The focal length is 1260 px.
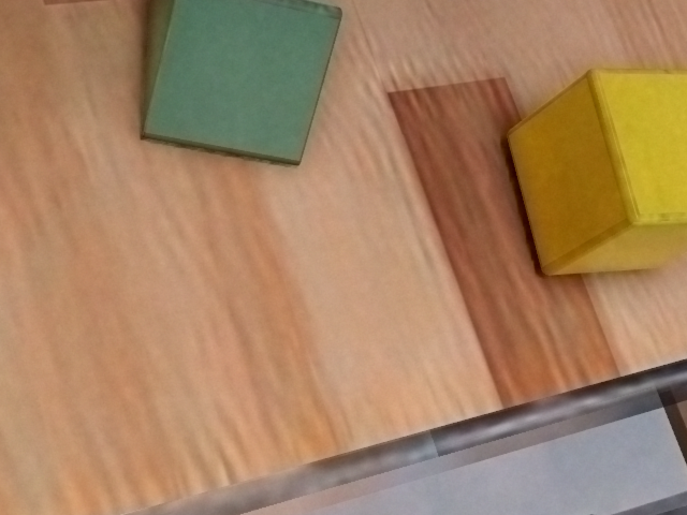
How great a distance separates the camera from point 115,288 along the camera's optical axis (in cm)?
20.3

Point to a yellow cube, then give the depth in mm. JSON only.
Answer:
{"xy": [588, 195], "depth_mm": 222}

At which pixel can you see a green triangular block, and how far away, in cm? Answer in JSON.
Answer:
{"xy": [236, 45], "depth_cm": 21.1}

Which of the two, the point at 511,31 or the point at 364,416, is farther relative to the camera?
the point at 511,31

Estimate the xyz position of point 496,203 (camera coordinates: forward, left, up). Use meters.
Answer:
(0.239, -0.029, 0.010)

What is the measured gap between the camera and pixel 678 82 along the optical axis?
0.23 meters

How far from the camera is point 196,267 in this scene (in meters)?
0.21

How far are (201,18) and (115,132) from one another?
0.02 m

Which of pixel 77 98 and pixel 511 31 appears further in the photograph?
pixel 511 31

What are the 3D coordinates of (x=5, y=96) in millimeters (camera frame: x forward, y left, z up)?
(207, 56, 27)

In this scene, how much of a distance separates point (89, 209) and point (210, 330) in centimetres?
2.8

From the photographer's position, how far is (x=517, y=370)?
0.23 meters

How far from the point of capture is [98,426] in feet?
0.63

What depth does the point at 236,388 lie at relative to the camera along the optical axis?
0.20 metres

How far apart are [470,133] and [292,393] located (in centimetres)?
6.6

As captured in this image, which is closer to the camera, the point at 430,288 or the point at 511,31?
the point at 430,288

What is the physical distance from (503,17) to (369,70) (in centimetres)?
3.6

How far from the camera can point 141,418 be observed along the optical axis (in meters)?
0.20

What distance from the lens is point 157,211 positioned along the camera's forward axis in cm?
21.1
